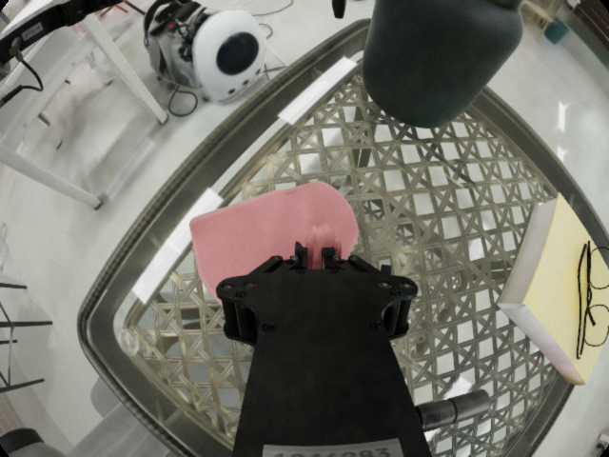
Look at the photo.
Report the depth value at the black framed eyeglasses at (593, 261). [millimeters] 170 mm.
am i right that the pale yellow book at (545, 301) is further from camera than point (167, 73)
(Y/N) N.
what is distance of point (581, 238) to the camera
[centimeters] 18.7 cm.
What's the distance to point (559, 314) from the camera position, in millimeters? 172 mm.
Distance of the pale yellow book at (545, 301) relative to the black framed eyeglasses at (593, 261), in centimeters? 11.3 cm.
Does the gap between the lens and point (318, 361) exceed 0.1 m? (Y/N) N.
